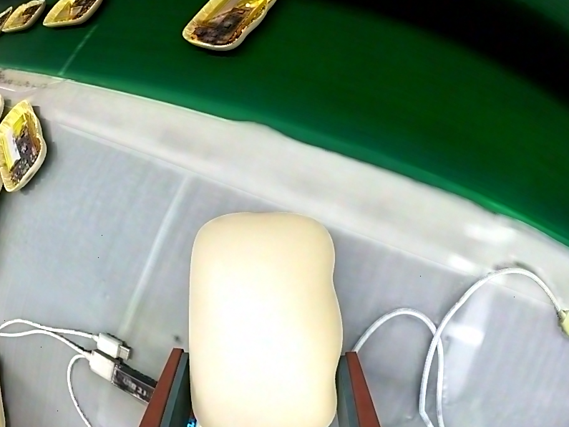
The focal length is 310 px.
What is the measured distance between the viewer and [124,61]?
25.4 centimetres

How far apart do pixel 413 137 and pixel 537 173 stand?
4.65 inches

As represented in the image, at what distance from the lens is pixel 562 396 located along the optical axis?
145 mm

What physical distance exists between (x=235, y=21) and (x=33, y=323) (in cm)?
30.2

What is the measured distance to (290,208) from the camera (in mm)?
195

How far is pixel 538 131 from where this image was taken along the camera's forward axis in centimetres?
20.8

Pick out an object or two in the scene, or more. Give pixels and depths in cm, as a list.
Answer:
- cream rounded tray [265, 380]: 9.7 cm

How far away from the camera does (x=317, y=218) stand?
192 millimetres

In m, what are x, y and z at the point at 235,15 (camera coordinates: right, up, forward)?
(-0.042, 0.172, 0.234)

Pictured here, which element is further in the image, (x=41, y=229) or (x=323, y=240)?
(x=41, y=229)

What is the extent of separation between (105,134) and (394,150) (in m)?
0.224

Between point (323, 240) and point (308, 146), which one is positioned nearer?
point (323, 240)

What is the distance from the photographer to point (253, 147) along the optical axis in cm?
20.5

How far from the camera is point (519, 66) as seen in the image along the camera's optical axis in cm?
22.6

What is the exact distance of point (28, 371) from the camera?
0.584 ft

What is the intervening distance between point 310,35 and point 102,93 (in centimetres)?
19.0

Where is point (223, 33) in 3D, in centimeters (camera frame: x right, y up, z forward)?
(-5.1, 15.0, 22.9)

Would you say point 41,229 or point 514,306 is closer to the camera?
point 514,306
